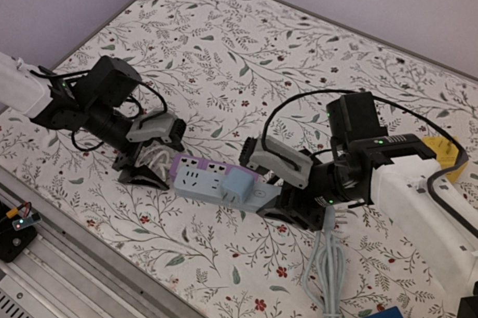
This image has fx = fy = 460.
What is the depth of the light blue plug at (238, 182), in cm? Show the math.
Physical span ~ 4.8 cm
Endpoints: (228, 198), (245, 172)
Apparent span = sqrt((245 - 228)**2 + (198 - 172)**2) = 31 px
Depth = focal length * physical span / apparent span = 460 * 4.8 / 31 = 71.2 cm
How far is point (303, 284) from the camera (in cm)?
67.0
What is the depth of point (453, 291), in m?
0.353
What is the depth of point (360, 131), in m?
0.553
